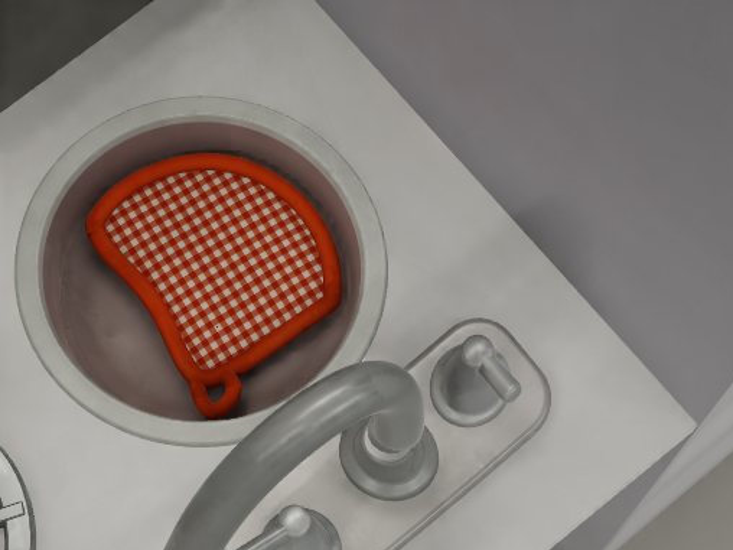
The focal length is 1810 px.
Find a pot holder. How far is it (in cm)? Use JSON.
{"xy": [176, 240], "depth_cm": 82.1}
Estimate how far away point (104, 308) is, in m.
0.827
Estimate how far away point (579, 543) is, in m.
1.068
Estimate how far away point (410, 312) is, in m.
0.795
